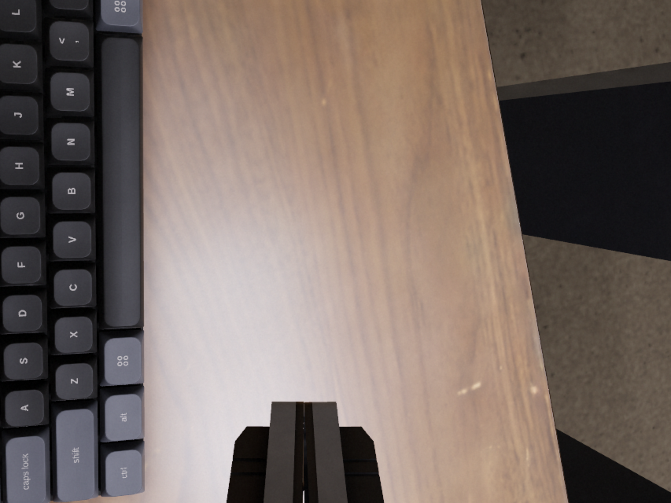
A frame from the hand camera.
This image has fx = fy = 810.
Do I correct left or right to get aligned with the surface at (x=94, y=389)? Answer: Looks like left.
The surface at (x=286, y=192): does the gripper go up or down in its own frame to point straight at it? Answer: In the gripper frame, pointing straight at the surface at (x=286, y=192) requires the gripper to move down.
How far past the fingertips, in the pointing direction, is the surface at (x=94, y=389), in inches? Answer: Around 5.6 in forward.
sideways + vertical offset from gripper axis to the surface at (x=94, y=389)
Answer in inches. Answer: Aligning the claw with the surface at (x=94, y=389) in gripper coordinates takes 3.3 in left and 3.0 in down.
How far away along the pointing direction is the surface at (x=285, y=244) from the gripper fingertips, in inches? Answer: Around 7.8 in forward.
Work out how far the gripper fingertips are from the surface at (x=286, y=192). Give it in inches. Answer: Something like 8.1 in.
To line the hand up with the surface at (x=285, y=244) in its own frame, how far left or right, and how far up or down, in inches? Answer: It's 0.3 in left and 1.5 in down in the gripper's frame.
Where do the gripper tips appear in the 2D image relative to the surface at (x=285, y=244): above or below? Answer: In the 2D image, the gripper tips are below the surface at (x=285, y=244).
